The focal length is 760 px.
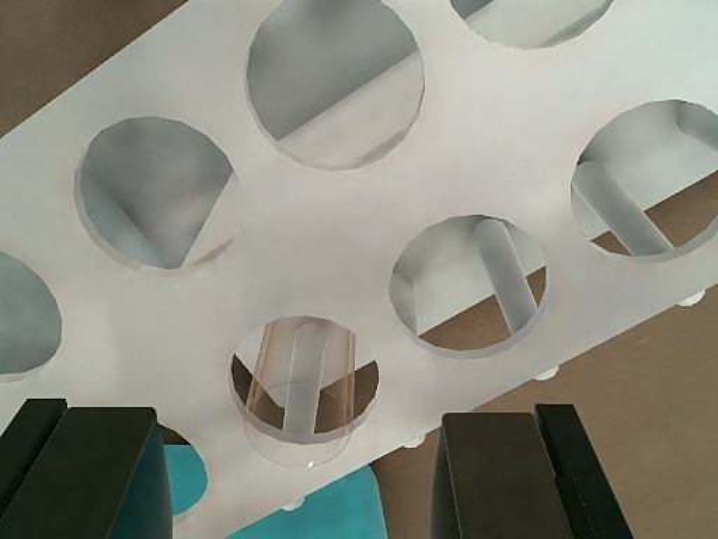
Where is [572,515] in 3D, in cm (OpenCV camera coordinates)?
(2.0, 2.3, 7.2)

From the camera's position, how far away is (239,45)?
0.302ft

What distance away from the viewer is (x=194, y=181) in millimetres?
191

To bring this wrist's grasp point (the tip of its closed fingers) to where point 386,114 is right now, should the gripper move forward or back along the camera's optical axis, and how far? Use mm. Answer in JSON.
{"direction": "forward", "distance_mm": 47}

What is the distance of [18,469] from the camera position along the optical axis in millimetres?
77

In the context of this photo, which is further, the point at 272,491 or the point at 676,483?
the point at 676,483

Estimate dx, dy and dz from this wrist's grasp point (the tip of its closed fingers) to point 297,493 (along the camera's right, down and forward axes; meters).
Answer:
(-0.003, 0.011, 0.027)

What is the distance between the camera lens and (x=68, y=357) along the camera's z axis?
0.362 feet

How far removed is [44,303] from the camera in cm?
14.7

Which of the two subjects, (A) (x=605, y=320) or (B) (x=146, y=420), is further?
(A) (x=605, y=320)

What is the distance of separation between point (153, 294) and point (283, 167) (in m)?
0.026

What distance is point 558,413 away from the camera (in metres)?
0.088

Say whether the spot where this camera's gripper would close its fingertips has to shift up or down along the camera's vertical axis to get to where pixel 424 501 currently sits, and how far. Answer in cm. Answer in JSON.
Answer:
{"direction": "down", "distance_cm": 5.0}

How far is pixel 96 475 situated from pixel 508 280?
0.349ft

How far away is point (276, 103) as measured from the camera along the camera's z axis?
182mm

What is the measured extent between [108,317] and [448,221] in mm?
106

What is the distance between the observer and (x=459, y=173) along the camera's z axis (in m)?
0.098

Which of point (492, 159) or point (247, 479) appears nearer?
point (492, 159)

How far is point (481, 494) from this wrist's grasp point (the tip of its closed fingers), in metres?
0.026

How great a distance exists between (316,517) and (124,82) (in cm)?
13.8

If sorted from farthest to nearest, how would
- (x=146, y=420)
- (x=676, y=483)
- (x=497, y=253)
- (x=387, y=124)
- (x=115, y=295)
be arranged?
(x=676, y=483)
(x=497, y=253)
(x=387, y=124)
(x=115, y=295)
(x=146, y=420)

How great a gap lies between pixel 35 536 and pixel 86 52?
0.476ft

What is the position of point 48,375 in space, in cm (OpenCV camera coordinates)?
(-4.6, 1.6, 11.2)

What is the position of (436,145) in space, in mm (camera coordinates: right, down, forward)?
(10, -16, 97)

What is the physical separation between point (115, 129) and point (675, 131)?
0.448 ft

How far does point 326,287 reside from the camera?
105 millimetres

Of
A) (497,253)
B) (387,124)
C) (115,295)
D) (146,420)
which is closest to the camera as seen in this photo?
(146,420)
